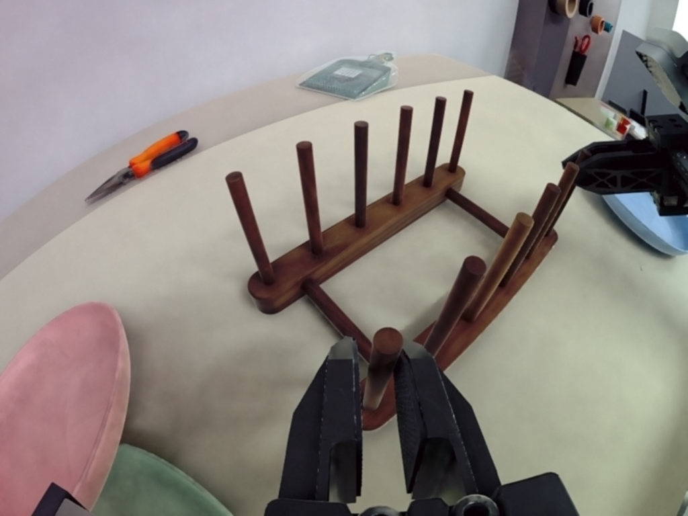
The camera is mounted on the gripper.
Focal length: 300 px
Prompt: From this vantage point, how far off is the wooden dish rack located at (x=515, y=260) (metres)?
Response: 0.155 metres

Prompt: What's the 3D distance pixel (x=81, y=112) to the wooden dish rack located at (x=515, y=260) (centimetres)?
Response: 60.2 centimetres

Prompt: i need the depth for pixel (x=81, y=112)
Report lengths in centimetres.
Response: 32.0 centimetres

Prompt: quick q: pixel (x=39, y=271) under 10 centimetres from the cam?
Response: No

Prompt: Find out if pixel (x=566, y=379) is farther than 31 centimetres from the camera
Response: No

